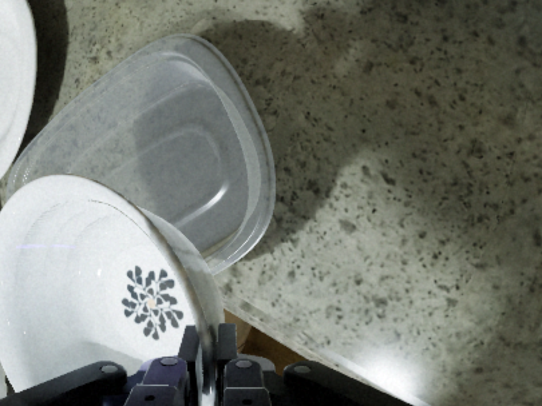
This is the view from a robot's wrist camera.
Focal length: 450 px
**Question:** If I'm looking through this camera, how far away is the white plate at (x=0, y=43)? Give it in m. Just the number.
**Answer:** 0.376

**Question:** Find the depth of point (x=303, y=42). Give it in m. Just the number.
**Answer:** 0.279

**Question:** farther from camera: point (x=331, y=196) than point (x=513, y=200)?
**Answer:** Yes.

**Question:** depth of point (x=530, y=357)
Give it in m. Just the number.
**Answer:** 0.240

